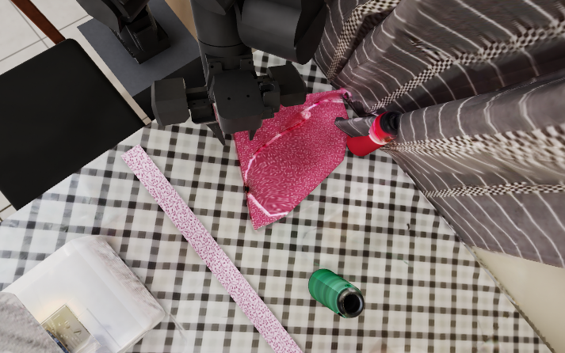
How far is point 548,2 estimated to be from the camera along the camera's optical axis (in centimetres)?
20.3

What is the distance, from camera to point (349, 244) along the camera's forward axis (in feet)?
1.48

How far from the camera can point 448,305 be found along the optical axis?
0.47 metres

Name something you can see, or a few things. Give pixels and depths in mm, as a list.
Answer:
- green cylinder [340, 300]: 322 mm
- red thread cone [357, 147]: 445 mm
- pink patterned fabric strip [261, 316]: 406 mm

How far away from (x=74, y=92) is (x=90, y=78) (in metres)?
0.05

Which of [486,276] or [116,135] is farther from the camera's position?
[116,135]

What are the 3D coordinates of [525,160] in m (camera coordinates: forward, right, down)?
(0.256, 0.228, -0.015)

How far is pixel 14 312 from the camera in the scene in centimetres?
20.6

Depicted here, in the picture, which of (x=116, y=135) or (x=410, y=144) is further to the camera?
(x=116, y=135)

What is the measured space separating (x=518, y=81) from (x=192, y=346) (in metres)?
0.51

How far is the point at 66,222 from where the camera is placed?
0.38 m

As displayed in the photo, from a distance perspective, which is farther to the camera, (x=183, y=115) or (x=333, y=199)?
(x=333, y=199)

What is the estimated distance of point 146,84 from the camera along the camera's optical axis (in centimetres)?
43.5

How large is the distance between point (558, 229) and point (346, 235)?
0.853 feet

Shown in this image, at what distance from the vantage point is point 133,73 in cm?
43.4

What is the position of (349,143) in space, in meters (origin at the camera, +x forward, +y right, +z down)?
(0.462, 0.112, -0.055)

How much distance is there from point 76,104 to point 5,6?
883 millimetres

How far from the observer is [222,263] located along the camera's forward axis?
40.8 cm
